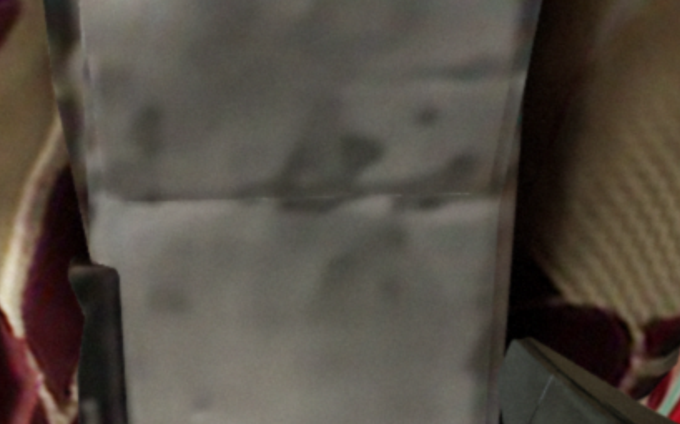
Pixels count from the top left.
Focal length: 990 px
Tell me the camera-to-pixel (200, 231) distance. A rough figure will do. 16 centimeters.
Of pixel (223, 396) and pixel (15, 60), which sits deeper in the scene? Pixel (223, 396).
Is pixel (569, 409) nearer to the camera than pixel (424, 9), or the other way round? Pixel (569, 409).
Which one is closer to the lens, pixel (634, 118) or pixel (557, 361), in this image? Pixel (557, 361).
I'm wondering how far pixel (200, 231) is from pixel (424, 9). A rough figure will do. 5 centimeters.
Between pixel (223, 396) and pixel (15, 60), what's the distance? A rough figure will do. 7 centimeters.
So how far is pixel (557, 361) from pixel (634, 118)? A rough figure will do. 5 centimeters.
